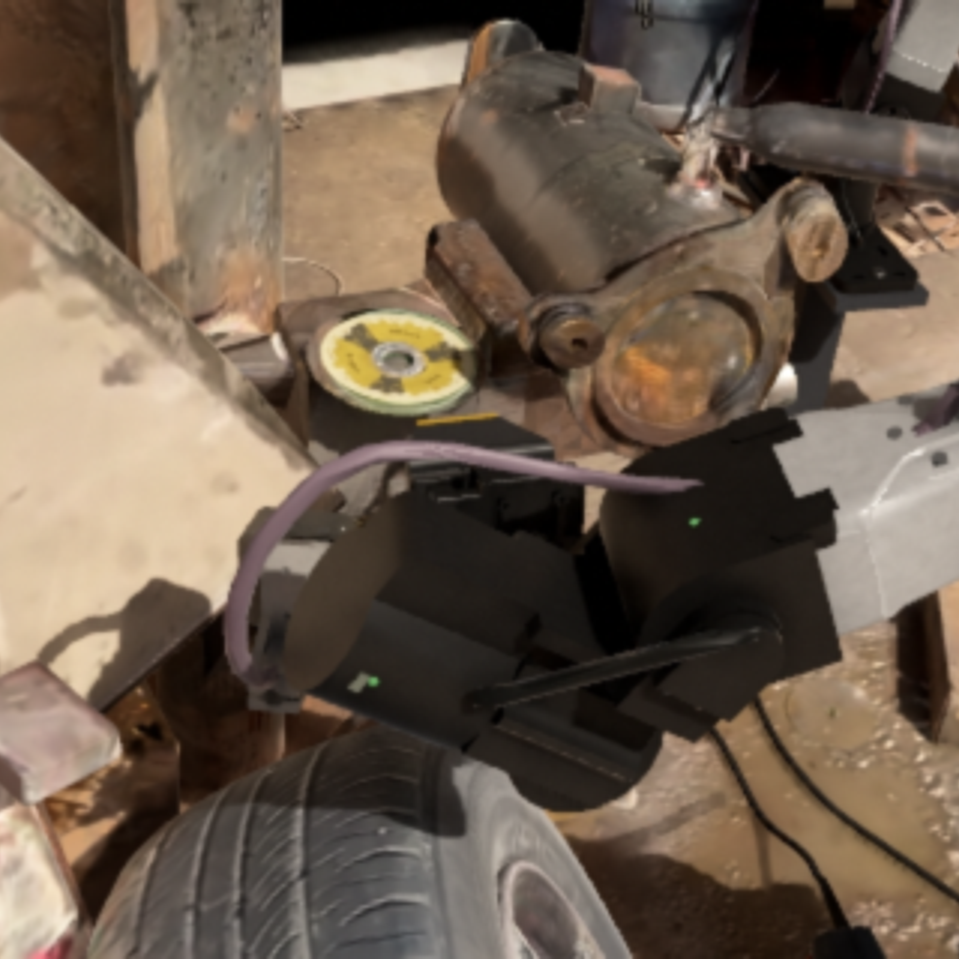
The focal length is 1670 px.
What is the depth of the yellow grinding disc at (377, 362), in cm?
80.2
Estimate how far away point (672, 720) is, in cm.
54.2
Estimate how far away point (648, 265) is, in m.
0.753
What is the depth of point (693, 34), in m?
2.486
